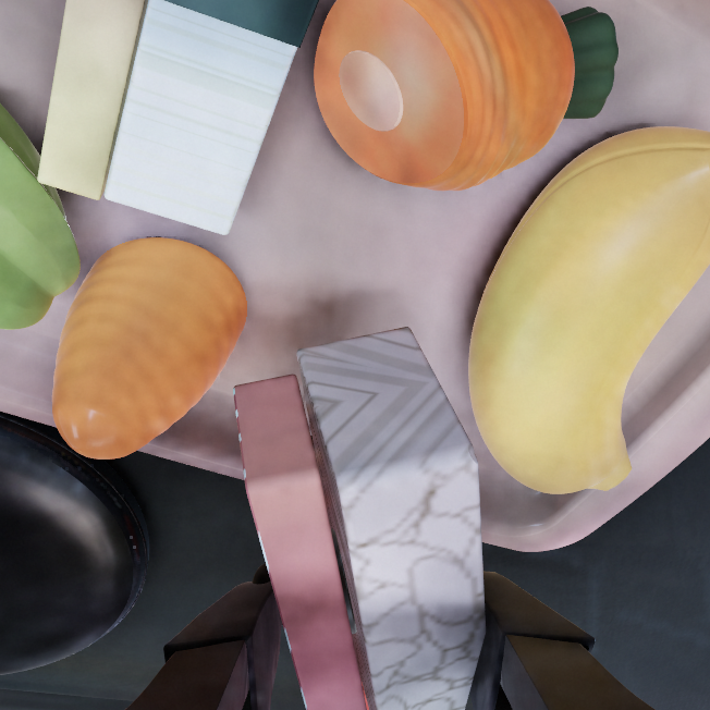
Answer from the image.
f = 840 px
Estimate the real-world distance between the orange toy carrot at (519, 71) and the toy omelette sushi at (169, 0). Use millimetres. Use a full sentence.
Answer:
The distance of the orange toy carrot at (519, 71) from the toy omelette sushi at (169, 0) is about 53 millimeters.
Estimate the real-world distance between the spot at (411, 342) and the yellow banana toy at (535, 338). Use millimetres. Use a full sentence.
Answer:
The distance of the spot at (411, 342) from the yellow banana toy at (535, 338) is about 34 millimeters.
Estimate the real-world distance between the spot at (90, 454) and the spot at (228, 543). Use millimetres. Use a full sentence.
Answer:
The distance of the spot at (90, 454) from the spot at (228, 543) is about 92 millimeters.
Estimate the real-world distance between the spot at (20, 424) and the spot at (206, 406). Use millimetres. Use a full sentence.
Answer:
The distance of the spot at (20, 424) from the spot at (206, 406) is about 44 millimeters.
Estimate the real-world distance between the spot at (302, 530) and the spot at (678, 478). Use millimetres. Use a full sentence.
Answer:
The distance of the spot at (302, 530) from the spot at (678, 478) is about 155 millimeters.
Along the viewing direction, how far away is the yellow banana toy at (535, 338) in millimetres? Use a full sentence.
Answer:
From the lens, the yellow banana toy at (535, 338) is about 160 millimeters away.
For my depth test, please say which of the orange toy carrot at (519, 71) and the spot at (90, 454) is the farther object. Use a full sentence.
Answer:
Of the pair the orange toy carrot at (519, 71) and the spot at (90, 454), the one farther out is the spot at (90, 454).
